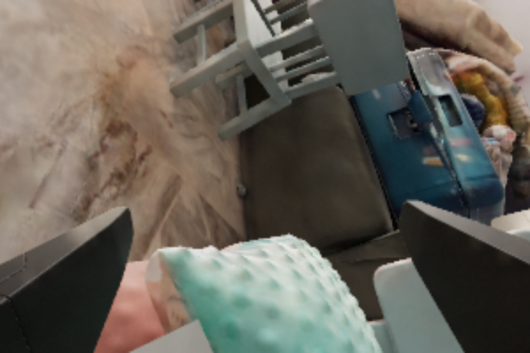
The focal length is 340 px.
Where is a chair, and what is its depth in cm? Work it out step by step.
Pixel: (380, 60)
Endpoints: (169, 86), (396, 10)
Apparent span = √((396 - 169)² + (86 - 10)²) = 239 px
True span ≈ 66.1 cm
Distance = focal length · true span / apparent span = 340 · 66.1 / 239 = 94.0 cm
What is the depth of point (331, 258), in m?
1.010
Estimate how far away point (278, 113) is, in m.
1.331
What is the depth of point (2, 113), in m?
0.574
